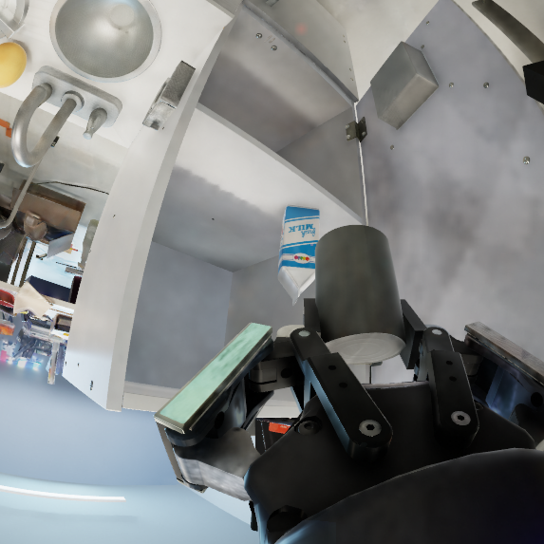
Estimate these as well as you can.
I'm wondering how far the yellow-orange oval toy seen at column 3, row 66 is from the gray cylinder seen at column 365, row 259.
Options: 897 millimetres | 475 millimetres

475 millimetres

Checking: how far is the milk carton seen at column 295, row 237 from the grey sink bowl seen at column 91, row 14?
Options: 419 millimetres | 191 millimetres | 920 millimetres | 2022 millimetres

419 millimetres

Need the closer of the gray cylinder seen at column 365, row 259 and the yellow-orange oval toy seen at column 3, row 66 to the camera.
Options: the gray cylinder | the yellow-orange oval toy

the gray cylinder

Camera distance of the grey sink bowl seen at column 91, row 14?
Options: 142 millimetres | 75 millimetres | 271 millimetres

271 millimetres

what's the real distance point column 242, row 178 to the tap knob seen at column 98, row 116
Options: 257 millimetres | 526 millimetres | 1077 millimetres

257 millimetres

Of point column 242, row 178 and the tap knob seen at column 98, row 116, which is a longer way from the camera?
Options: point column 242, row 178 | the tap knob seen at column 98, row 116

the tap knob seen at column 98, row 116

